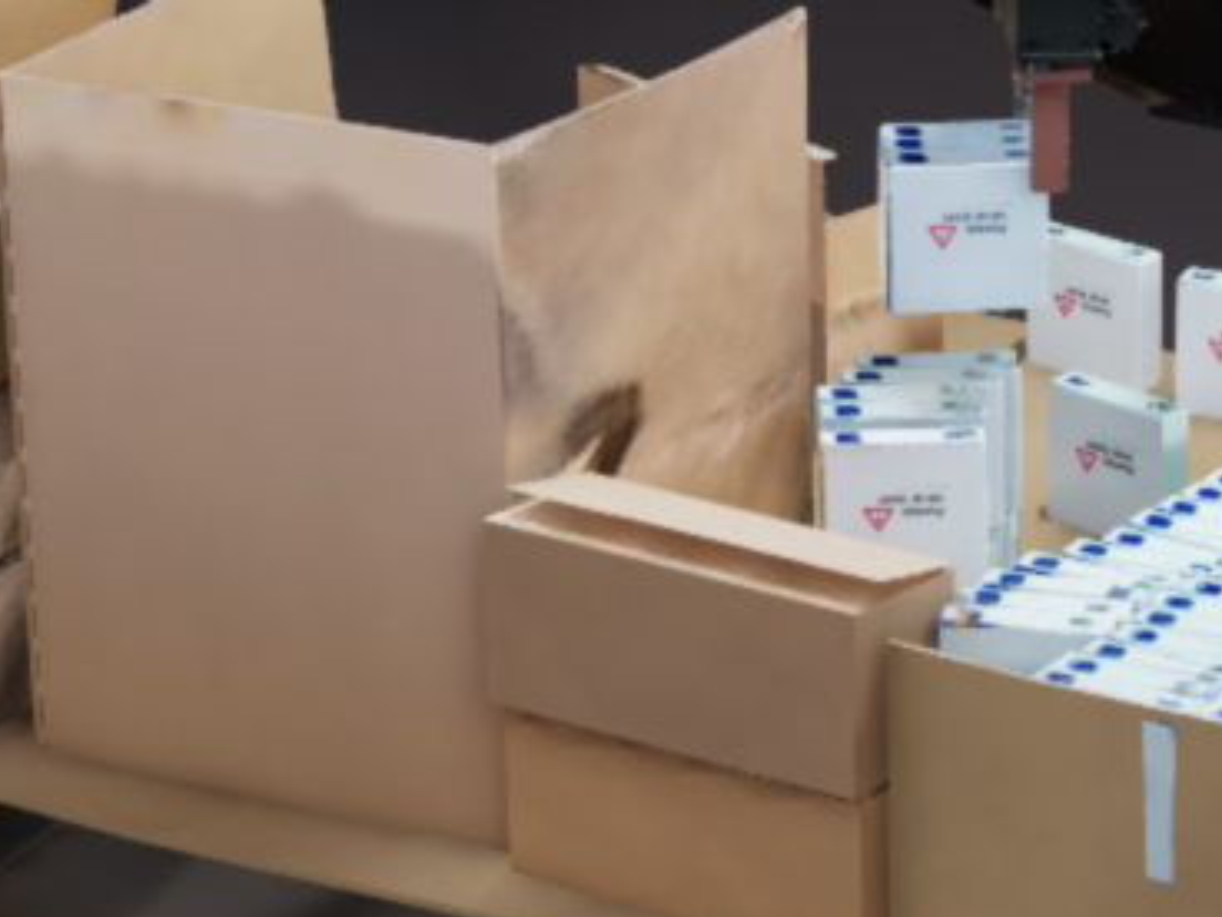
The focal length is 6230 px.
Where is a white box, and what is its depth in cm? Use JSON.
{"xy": [981, 244], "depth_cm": 330.7}
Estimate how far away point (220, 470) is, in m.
3.145
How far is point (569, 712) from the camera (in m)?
3.067
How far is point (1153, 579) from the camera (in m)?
3.061
